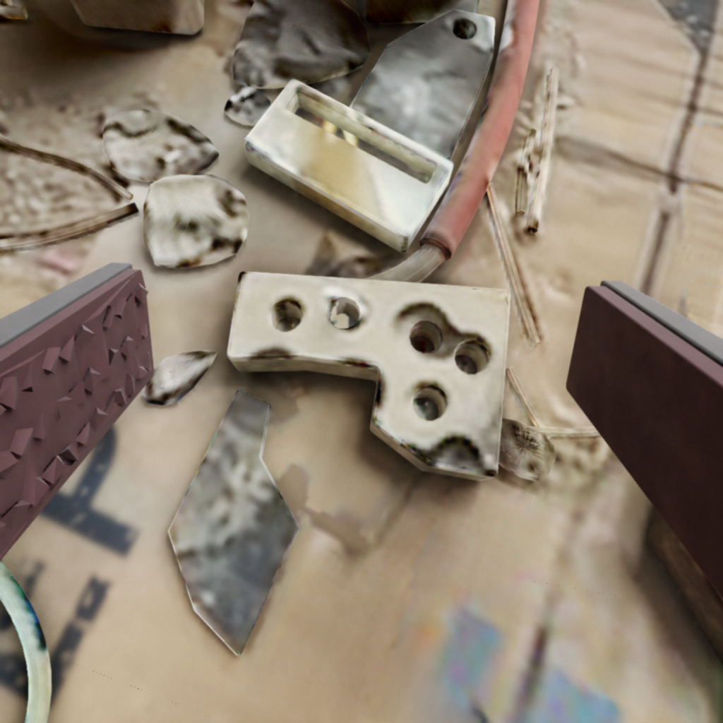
Q: What is the distance between the camera and the pale green ring at column 36, row 693? [m] Digits only.
A: 0.098
Q: Tell me the distance from the viewpoint to pixel column 466, row 109. [m] Digits only.
A: 0.131
Q: Estimate depth: the cream block at column 429, row 351. [m] Digits only.
A: 0.117
Q: please estimate depth for pixel column 650, row 426
[m] Digits only.
A: 0.071
Q: How far off is pixel column 672, row 573 from whoever took this picture? [m] Digits only.
A: 0.106
